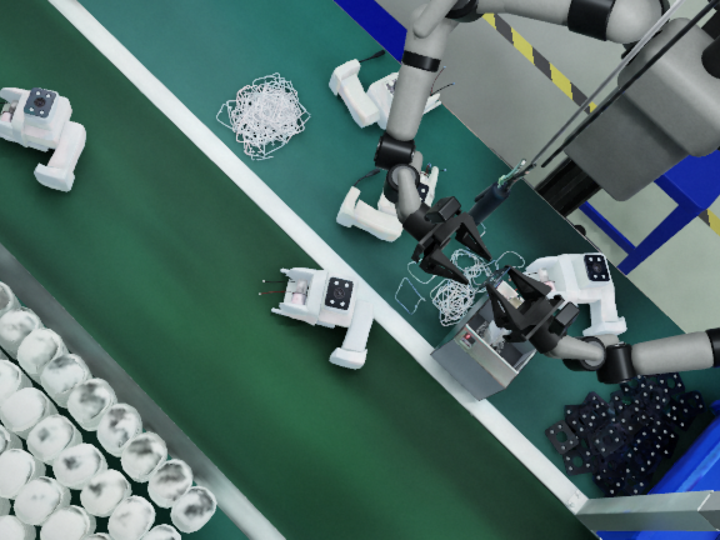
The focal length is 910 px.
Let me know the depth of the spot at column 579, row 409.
About 178cm
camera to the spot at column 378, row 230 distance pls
About 175cm
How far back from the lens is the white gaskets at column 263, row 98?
About 181cm
